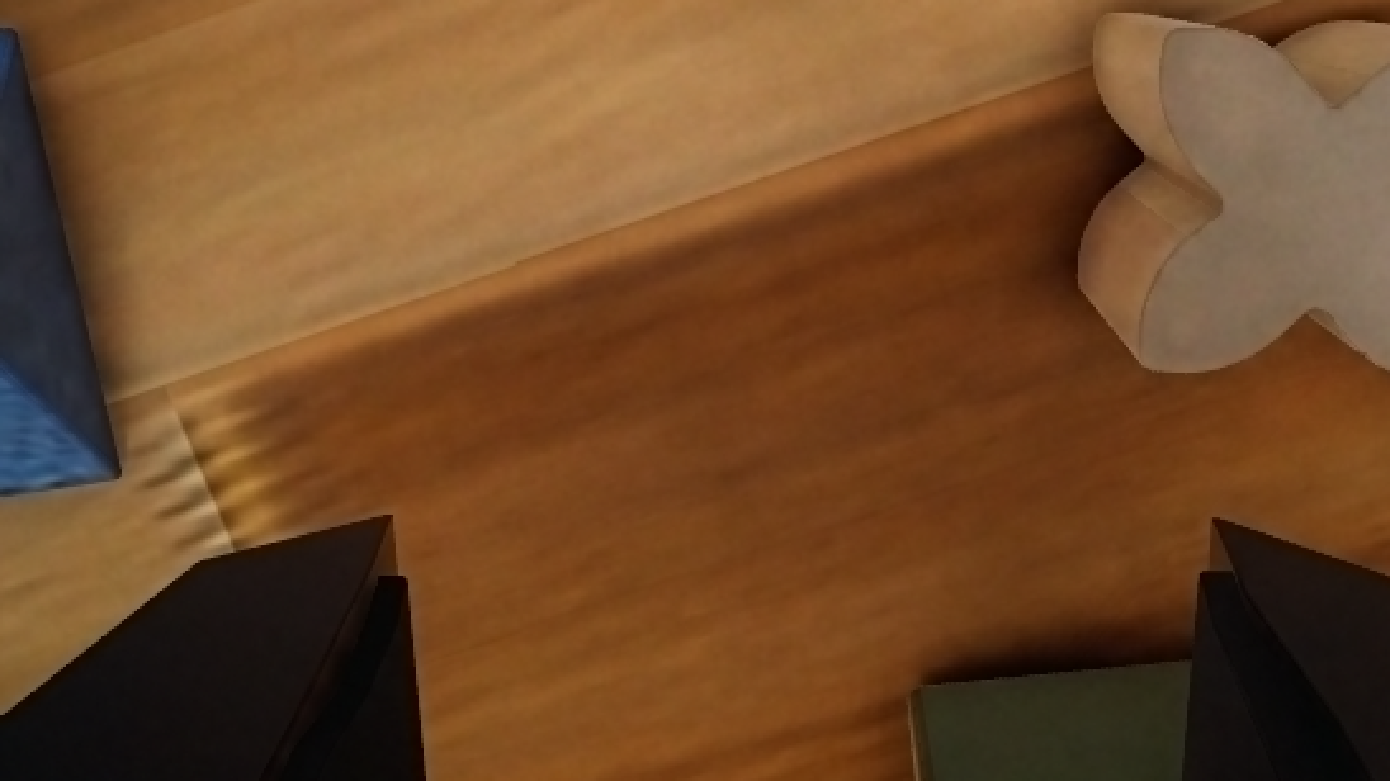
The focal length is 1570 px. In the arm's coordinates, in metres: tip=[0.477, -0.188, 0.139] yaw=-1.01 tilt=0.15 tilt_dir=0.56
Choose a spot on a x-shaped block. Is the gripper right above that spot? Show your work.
X-shaped block: pixel (1213, 275)
Spot straight below the gripper: (817, 428)
Error right in the picture ≈ 0.027 m
Error up in the picture ≈ 0.019 m
Picture right, in the arm's axes = (cos(yaw), sin(yaw)) = (cos(-1.01), sin(-1.01)) = (0.532, -0.847)
Picture up, in the arm's axes = (-sin(yaw), cos(yaw)) = (0.847, 0.532)
Move = error right × picture right + error up × picture up = 0.027 × (0.532, -0.847) + 0.019 × (0.847, 0.532) = (0.030, -0.013) m
Target = tip + move = (0.477, -0.188) + (0.030, -0.013) = (0.507, -0.201) m
Distance to move = √(0.030² + (-0.013)²) = 0.033 m
Lined up (within 0.02 m)? 0.033 ≥ 0.02, so no
